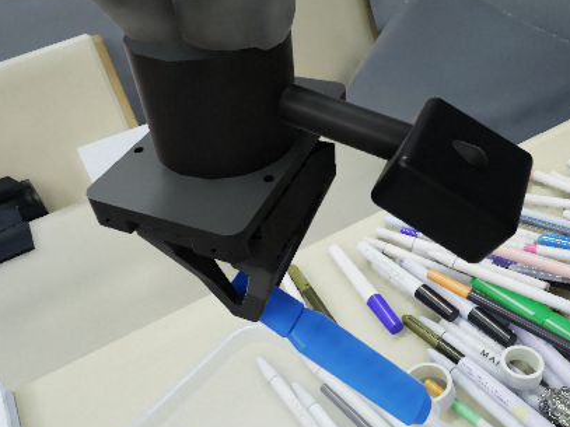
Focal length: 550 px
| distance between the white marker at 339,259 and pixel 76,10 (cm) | 126 |
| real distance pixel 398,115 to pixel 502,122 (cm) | 24 |
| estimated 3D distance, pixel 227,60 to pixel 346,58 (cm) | 161 |
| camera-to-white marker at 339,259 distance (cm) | 62 |
